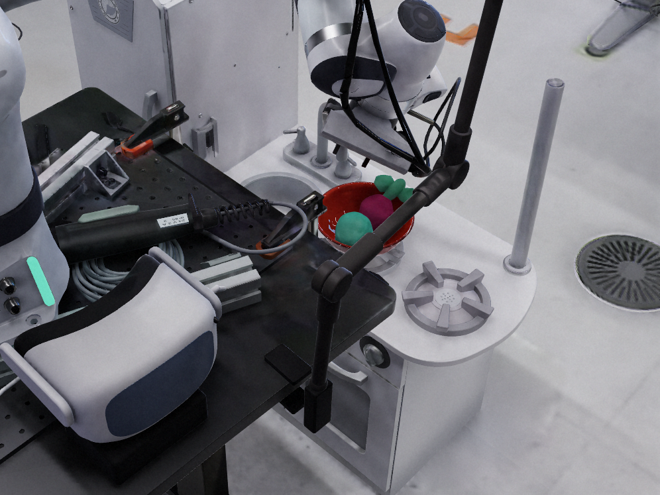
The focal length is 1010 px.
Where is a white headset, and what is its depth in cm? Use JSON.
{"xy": [151, 338], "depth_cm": 94.9}
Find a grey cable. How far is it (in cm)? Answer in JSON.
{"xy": [271, 202], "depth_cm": 122.5}
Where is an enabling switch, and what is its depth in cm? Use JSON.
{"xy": [134, 222], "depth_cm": 119.1}
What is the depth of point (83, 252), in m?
1.175
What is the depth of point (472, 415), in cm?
193.3
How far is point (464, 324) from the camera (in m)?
1.524
